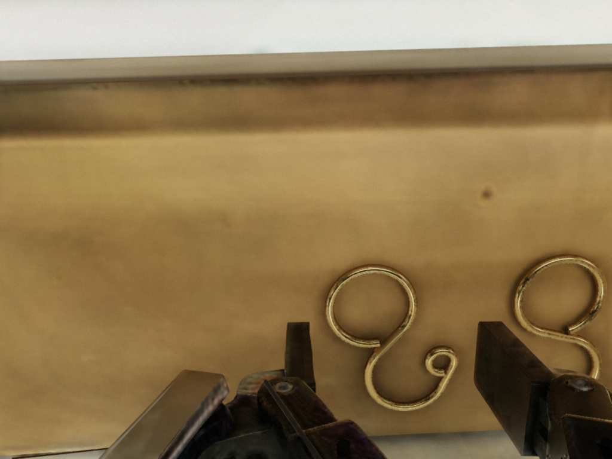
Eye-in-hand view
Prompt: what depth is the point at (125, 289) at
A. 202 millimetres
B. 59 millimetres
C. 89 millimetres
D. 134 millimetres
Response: A

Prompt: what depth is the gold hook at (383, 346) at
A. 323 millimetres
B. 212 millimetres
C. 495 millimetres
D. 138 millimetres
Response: B

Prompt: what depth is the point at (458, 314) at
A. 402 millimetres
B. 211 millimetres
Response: B

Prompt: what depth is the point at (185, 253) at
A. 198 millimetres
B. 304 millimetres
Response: A

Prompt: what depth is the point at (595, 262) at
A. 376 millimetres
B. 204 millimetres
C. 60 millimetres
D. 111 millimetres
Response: B

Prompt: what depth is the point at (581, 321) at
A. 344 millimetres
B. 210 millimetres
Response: B

